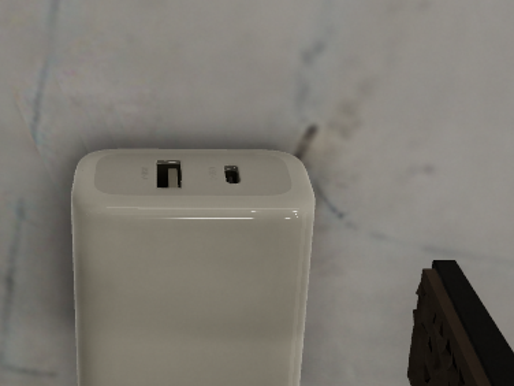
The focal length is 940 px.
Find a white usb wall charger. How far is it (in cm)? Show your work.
Location: (239, 247)
Edge pixels: (73, 279), (308, 279)
Apparent size = 308 - 73 = 235 px
Actual size ~ 4.6 cm
Distance = focal length * actual size / apparent size = 940 * 4.6 / 235 = 18.4 cm
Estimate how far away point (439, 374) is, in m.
0.15
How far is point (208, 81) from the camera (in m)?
0.19
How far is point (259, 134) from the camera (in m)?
0.20
